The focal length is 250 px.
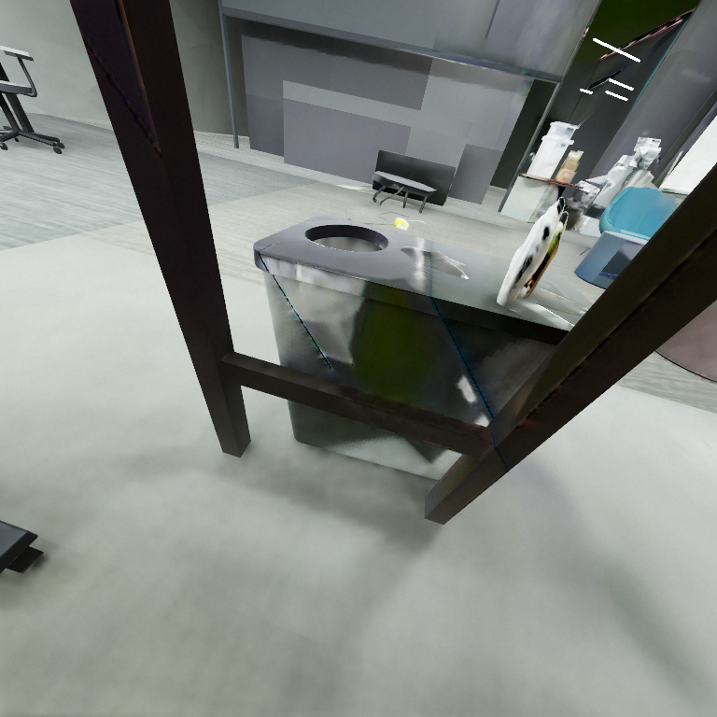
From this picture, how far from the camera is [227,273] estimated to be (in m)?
1.350

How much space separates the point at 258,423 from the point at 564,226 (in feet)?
2.546

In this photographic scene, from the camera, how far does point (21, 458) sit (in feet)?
1.827

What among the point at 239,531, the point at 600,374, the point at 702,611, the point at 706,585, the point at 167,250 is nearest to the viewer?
the point at 600,374

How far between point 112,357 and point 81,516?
499 millimetres

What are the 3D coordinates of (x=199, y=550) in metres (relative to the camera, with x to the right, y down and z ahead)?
(-0.311, 0.375, 0.494)

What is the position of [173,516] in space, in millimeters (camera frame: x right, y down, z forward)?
(-386, 329, 527)

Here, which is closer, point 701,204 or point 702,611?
point 701,204

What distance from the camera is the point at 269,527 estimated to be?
0.542 m

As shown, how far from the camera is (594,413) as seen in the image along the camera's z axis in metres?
1.013

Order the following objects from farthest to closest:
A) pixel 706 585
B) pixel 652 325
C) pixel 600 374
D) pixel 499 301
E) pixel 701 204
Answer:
1. pixel 706 585
2. pixel 499 301
3. pixel 600 374
4. pixel 652 325
5. pixel 701 204

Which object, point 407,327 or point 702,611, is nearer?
point 407,327

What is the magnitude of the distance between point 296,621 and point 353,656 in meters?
0.110

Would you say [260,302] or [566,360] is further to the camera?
[260,302]

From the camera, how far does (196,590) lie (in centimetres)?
45.3

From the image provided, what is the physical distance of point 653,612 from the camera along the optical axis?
0.547 metres

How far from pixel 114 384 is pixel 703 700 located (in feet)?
4.821

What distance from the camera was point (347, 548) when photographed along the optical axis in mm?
538

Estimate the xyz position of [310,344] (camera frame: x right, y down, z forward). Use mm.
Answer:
(-85, -24, 450)

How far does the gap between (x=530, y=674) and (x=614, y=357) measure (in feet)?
1.932

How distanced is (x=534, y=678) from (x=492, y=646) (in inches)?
2.90

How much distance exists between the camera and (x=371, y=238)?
1.844 feet

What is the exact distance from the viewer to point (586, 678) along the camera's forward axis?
45.6 centimetres
